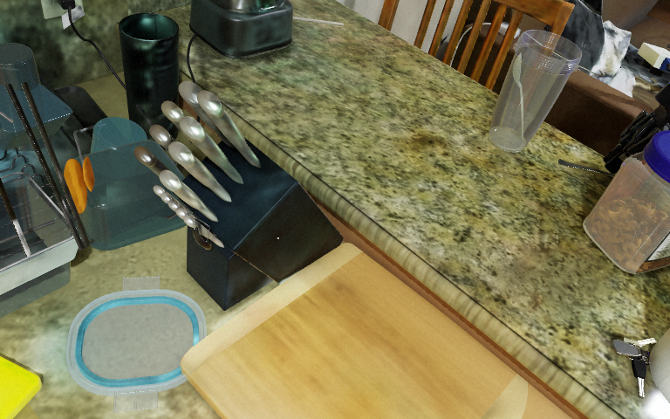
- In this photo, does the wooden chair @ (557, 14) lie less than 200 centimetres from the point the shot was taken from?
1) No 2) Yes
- 2
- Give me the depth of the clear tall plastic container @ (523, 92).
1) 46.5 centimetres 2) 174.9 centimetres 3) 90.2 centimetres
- 3
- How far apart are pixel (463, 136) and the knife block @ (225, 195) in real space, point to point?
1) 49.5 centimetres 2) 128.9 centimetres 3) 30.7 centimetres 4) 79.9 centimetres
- 1
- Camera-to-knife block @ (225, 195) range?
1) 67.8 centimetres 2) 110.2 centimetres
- 1
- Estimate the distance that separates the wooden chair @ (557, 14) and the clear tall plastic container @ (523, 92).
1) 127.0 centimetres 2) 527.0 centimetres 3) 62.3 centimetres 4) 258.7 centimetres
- 3
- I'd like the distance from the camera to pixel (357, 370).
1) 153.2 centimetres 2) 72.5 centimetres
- 2
